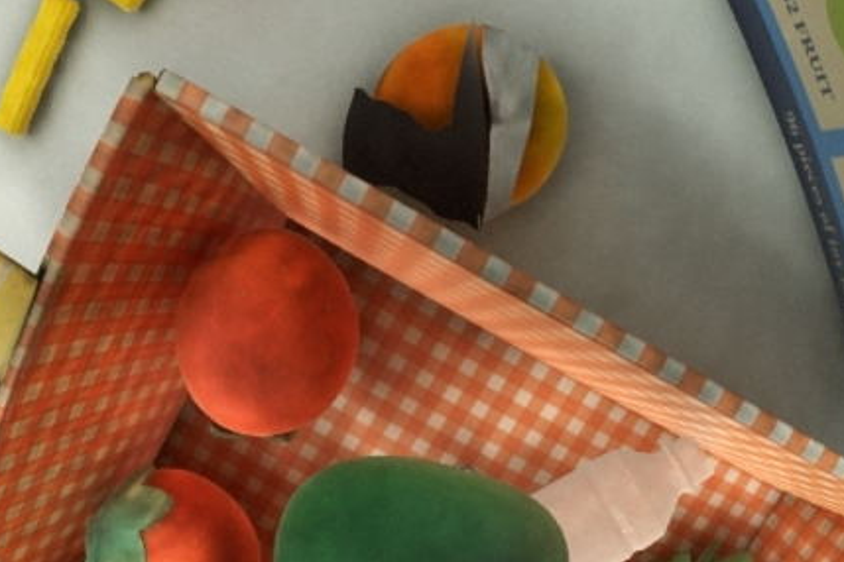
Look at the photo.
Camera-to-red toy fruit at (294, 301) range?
6.9 in
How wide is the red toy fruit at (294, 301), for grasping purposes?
2.0 in
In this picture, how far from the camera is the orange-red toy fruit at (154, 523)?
7.1 in
